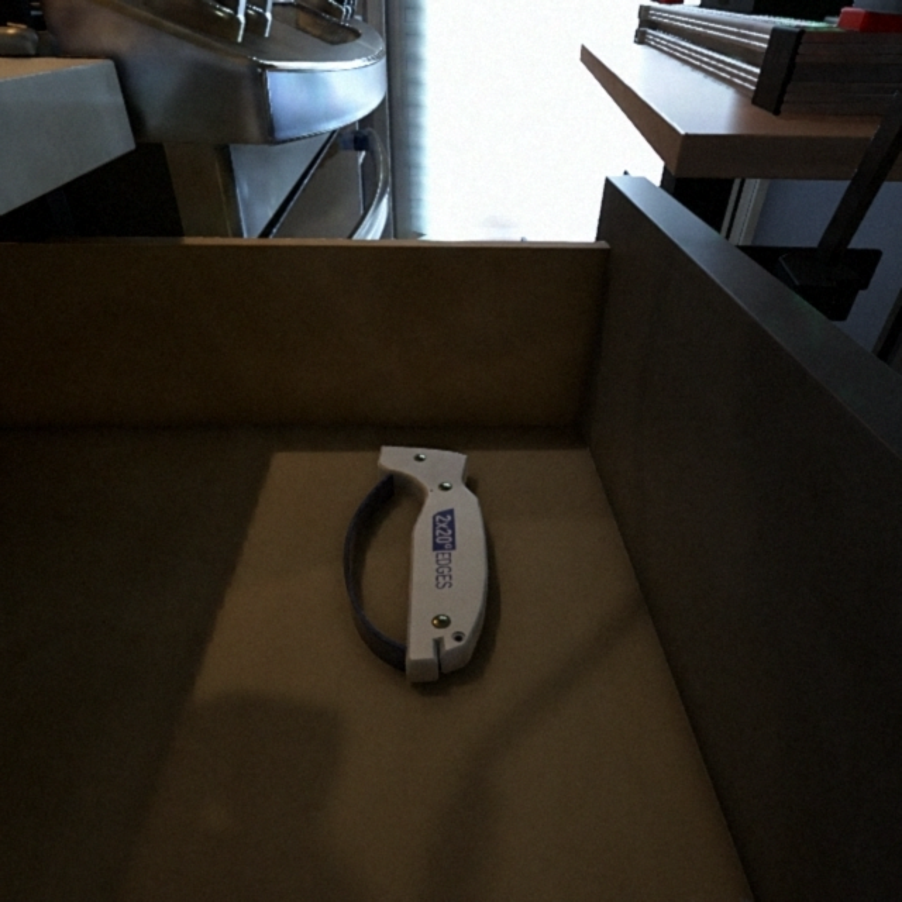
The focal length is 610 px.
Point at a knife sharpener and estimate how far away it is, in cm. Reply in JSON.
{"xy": [441, 534], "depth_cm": 28.2}
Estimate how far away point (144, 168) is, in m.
0.331
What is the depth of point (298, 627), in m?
0.255
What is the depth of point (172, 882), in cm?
18.1
